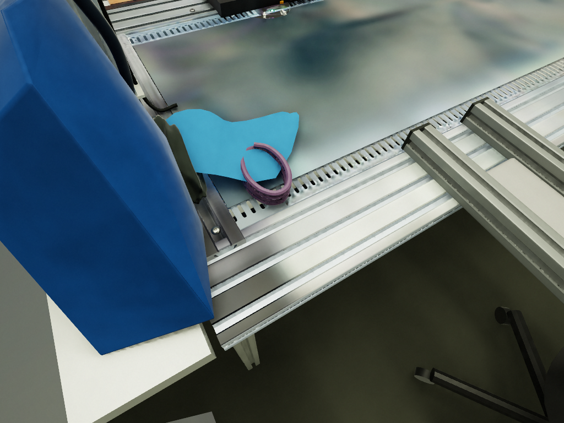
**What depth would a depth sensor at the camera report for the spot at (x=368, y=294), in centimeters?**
104.4cm

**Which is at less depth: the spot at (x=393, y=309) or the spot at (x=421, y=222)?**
the spot at (x=421, y=222)

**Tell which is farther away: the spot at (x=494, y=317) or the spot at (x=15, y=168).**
the spot at (x=494, y=317)

